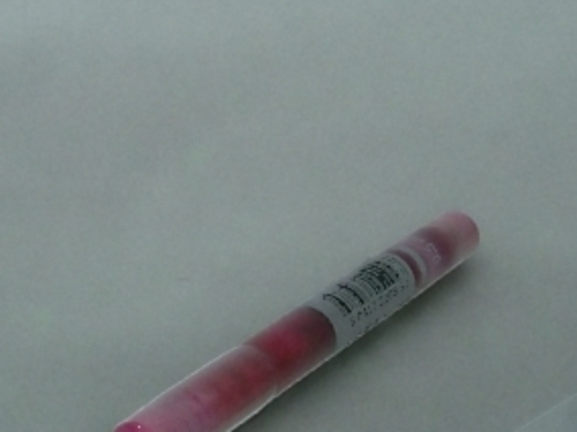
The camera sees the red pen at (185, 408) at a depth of 0.263 meters.
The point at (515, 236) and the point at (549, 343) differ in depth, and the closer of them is the point at (549, 343).
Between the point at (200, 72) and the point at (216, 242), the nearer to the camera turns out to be the point at (216, 242).
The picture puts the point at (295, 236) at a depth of 0.362 meters.
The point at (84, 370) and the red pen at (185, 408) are 0.040 meters apart.
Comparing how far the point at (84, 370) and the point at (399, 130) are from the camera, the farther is the point at (399, 130).
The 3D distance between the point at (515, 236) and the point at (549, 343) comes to 0.054 meters.
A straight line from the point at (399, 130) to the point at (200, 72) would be 0.071 meters long.
